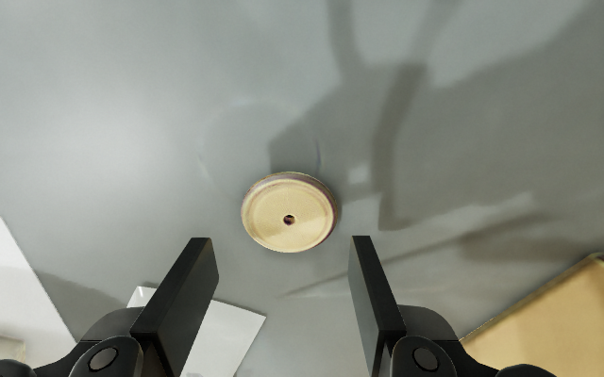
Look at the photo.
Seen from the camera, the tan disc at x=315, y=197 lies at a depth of 0.100 m.
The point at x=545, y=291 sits 0.131 m from the camera.
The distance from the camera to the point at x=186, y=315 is 0.073 m.
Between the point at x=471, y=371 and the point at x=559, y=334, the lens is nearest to the point at x=471, y=371.
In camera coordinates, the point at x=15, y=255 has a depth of 0.121 m.
